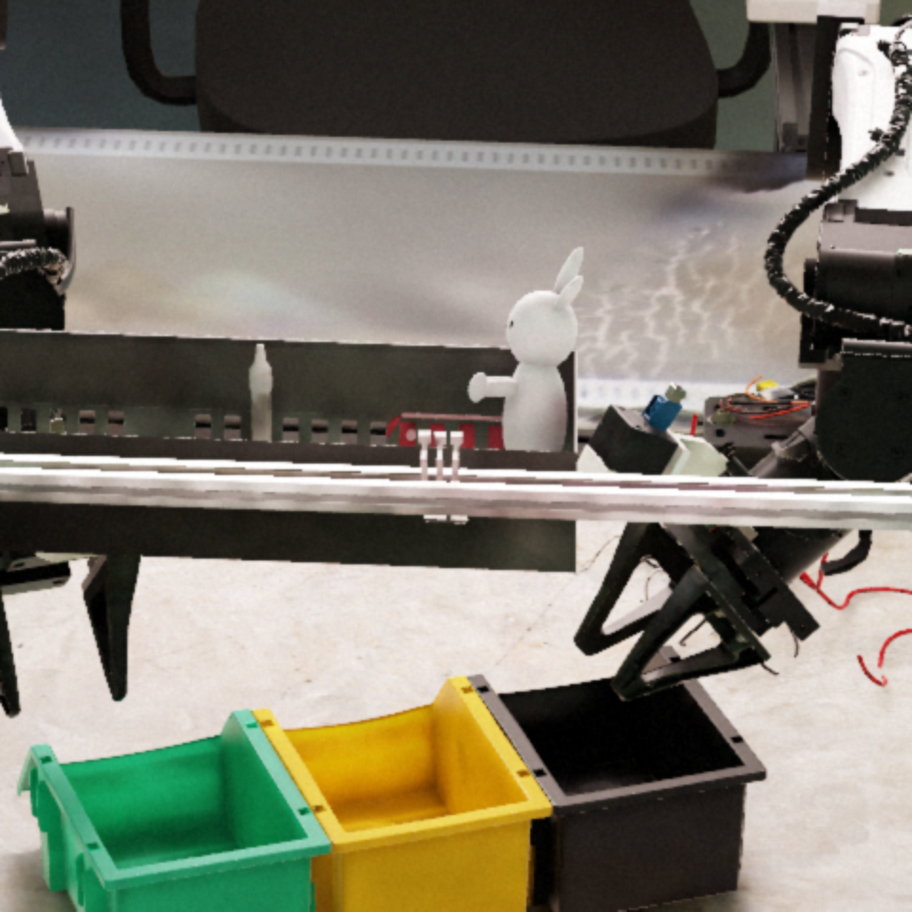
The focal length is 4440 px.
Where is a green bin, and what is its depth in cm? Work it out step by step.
Position in the image: (171, 844)
Edges: (30, 810), (311, 810)
Apparent size = 311 − 30 = 281 px
Physical size ≈ 15.3 cm
Depth = focal length × physical size / apparent size = 4440 × 15.3 / 281 = 241.8 cm
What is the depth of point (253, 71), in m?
4.09
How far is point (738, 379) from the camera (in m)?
2.90
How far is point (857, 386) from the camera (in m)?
2.16
